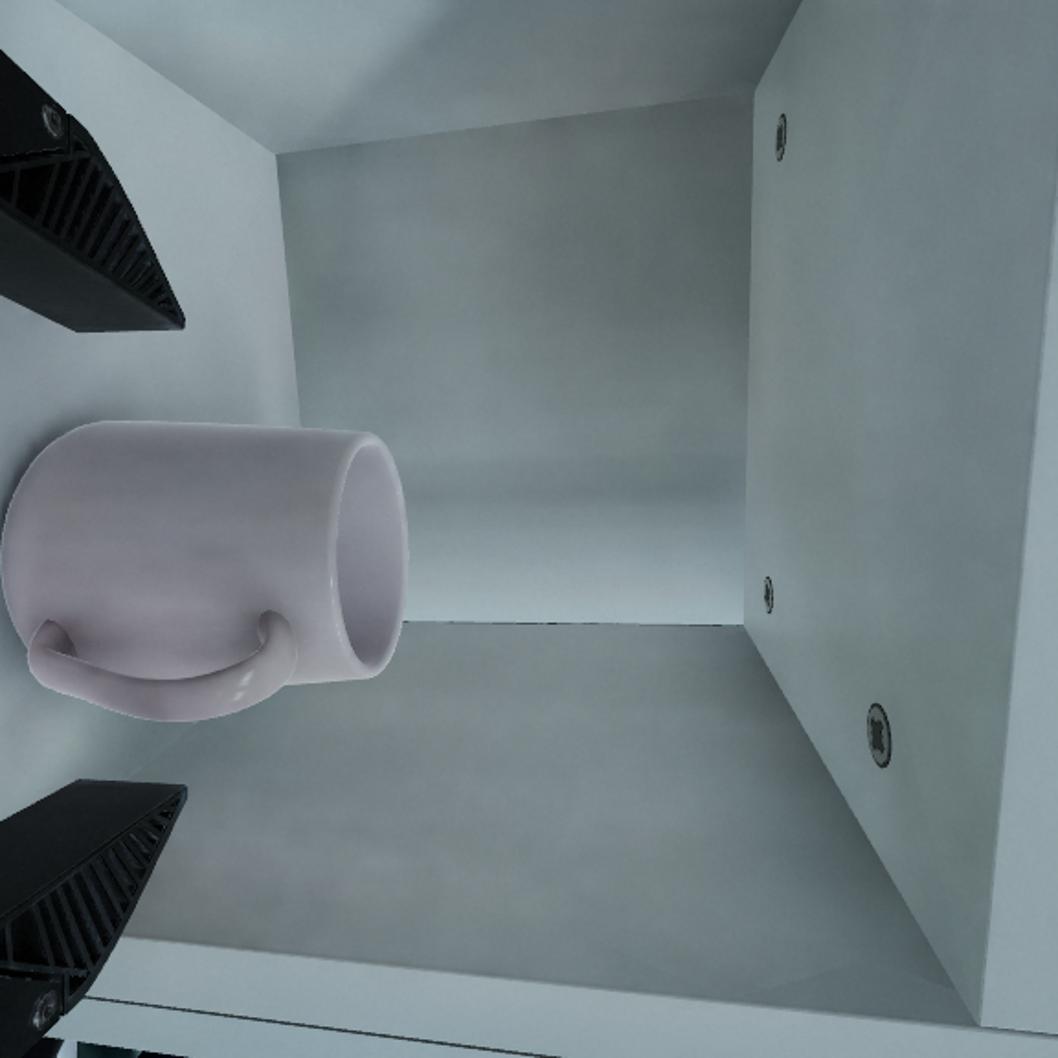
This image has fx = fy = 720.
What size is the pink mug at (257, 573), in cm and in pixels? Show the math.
Real size ≈ 11.8 cm
Edges: (0, 565), (407, 579)
Size in pixels = √((407 - 0)² + (579 - 565)²) = 407 px
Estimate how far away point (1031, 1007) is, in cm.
13.8
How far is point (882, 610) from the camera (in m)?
0.186
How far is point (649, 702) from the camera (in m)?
0.291
